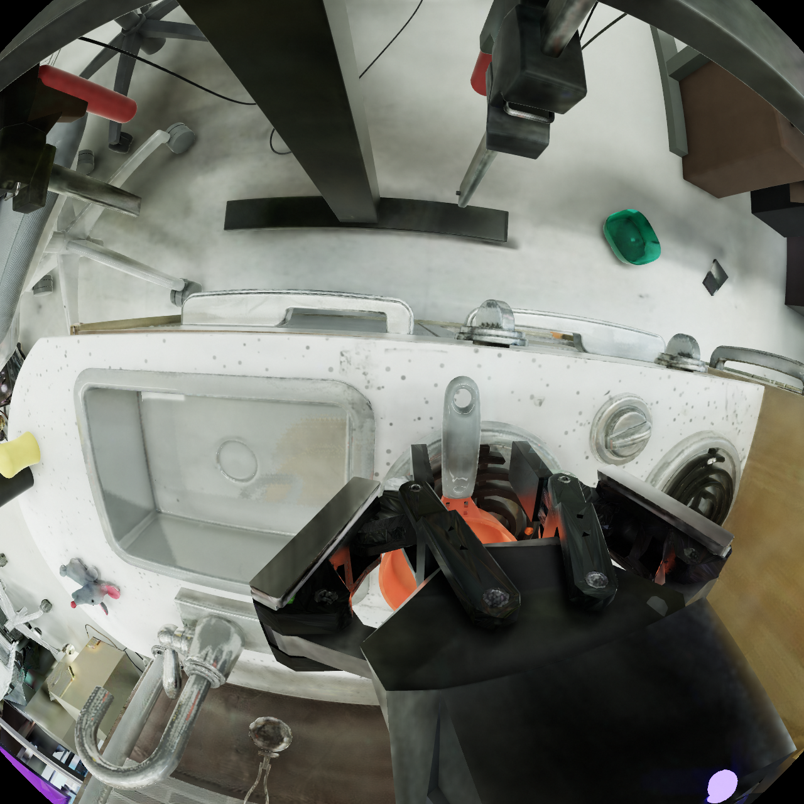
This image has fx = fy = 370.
the oven knob at <502, 324> lateral side vs the fingertips	right
sideways offset of the yellow cylinder from fingertips	38 cm to the left
the point at <270, 515> left-right offset from the jaws	15 cm to the left
